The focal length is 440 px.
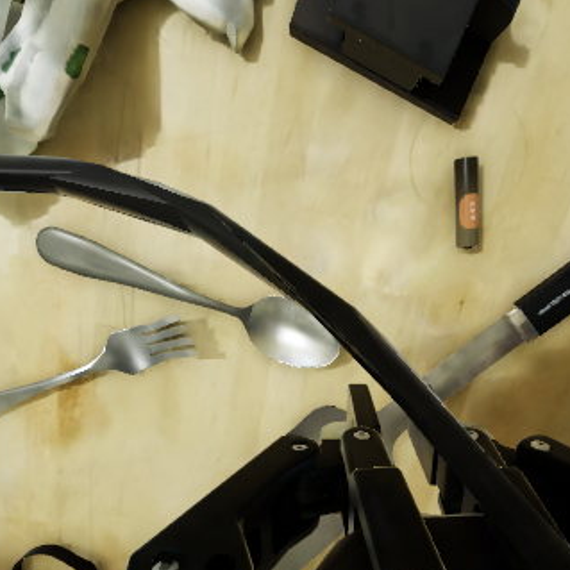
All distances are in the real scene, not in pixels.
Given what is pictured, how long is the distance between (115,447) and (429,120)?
297 mm

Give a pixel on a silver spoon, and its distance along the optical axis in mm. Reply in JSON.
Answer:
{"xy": [302, 336], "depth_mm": 285}

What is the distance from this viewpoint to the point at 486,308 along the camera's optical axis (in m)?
0.282

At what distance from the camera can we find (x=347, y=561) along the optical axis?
74 mm

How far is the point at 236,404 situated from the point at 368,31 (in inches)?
8.75

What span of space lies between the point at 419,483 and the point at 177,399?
0.622ft

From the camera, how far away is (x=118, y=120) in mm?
284

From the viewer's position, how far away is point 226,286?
0.957 feet

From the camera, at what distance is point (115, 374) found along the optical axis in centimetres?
30.4

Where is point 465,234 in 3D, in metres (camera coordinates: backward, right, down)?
(-0.264, 0.109, -0.024)

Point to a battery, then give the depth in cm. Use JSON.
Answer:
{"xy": [463, 224], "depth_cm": 26.4}

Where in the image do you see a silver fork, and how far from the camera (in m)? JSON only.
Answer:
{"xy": [115, 356], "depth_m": 0.296}

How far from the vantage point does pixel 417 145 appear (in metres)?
0.274

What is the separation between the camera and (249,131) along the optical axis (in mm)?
280

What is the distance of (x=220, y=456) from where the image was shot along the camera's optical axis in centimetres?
30.7

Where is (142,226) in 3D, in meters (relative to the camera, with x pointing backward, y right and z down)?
(-0.291, -0.083, -0.027)

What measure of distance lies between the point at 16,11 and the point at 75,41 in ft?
0.158
